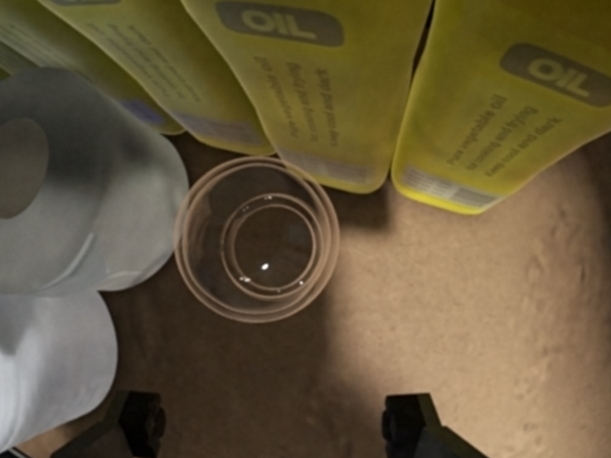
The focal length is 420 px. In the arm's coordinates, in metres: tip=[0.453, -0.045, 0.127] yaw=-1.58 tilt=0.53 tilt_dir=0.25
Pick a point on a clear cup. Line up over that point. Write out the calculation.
Clear cup: pixel (268, 262)
Spot straight below the gripper: (305, 358)
Error right in the picture ≈ -0.003 m
Error up in the picture ≈ 0.050 m
Picture right, in the arm's axes = (cos(yaw), sin(yaw)) = (cos(-1.58), sin(-1.58)) = (-0.009, -1.000)
Picture up, in the arm's axes = (-sin(yaw), cos(yaw)) = (1.000, -0.009)
Move = error right × picture right + error up × picture up = -0.003 × (-0.009, -1.000) + 0.050 × (1.000, -0.009) = (0.050, 0.003) m
Goal = tip + move = (0.453, -0.045) + (0.050, 0.003) = (0.503, -0.042) m
Length of the move = √(0.050² + 0.003²) = 0.050 m
Lined up to begin with (within 0.02 m)? 0.050 ≥ 0.02, so no
